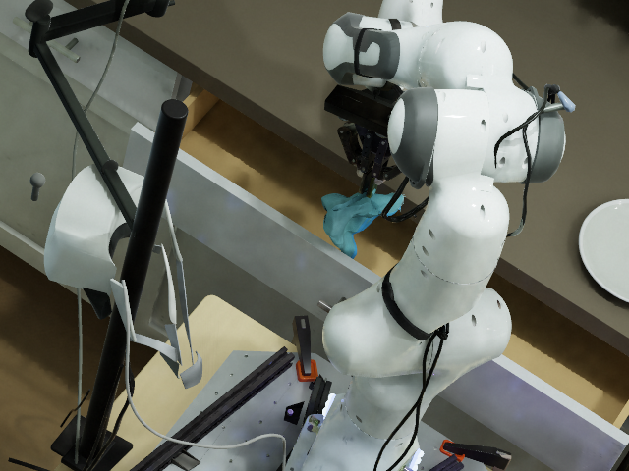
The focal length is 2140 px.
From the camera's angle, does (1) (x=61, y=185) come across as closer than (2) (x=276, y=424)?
No

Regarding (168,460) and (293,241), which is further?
(293,241)

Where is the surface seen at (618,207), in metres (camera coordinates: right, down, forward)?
(0.475, -0.044, 3.343)

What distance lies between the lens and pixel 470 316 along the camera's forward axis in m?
2.781

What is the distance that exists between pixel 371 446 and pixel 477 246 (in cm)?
47.7

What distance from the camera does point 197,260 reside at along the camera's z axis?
3747mm

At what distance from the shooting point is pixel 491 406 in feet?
10.791

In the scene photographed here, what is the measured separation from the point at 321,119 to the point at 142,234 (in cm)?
79.3

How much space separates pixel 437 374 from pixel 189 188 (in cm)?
68.2

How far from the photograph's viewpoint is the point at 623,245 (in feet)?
10.900

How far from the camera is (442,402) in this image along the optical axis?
3627 millimetres

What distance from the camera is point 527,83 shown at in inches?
137.13

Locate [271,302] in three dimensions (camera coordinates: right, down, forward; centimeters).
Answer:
(-7.4, 11.7, 371.0)

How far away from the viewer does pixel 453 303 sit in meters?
2.665

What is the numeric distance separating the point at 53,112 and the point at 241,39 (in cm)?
44.6

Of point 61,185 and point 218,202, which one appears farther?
point 61,185

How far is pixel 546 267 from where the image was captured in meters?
3.273
